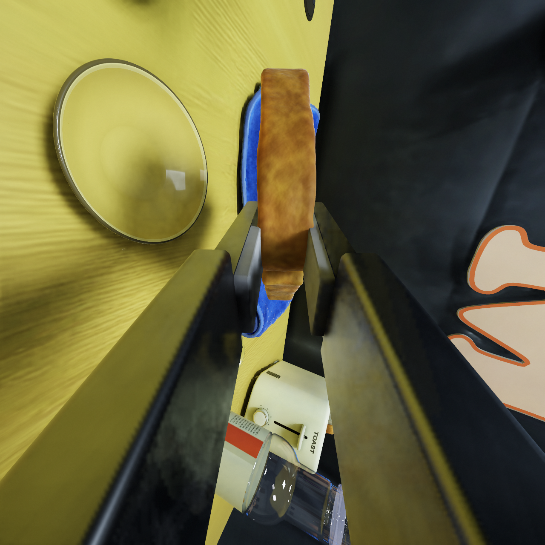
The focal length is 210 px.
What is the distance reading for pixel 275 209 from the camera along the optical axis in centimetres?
6.0

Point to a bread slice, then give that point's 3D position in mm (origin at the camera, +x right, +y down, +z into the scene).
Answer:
(295,139), at (7, -38, 61)

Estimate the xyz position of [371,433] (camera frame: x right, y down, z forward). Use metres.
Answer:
(0.011, 0.018, 0.024)

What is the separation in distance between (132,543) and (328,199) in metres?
0.538

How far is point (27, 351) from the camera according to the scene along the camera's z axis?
110mm

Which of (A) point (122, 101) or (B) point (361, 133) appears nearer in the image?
(A) point (122, 101)

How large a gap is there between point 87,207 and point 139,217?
37 millimetres

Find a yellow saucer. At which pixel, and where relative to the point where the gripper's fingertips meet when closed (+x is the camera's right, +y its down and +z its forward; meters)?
(125, 106), offset (-0.087, -0.074, 0.032)

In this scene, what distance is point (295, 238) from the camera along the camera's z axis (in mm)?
63

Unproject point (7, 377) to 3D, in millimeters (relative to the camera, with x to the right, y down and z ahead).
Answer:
(-132, 52, 105)

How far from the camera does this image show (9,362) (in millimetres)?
105

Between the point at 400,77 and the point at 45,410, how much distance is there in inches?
25.38

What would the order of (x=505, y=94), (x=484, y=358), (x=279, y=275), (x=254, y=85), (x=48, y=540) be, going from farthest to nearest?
1. (x=484, y=358)
2. (x=505, y=94)
3. (x=254, y=85)
4. (x=279, y=275)
5. (x=48, y=540)

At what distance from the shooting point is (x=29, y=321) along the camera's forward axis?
0.108m

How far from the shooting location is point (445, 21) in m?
0.365

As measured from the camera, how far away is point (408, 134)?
391 millimetres

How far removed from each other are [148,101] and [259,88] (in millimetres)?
159

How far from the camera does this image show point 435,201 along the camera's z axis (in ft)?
1.259

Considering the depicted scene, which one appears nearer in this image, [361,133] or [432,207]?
[432,207]
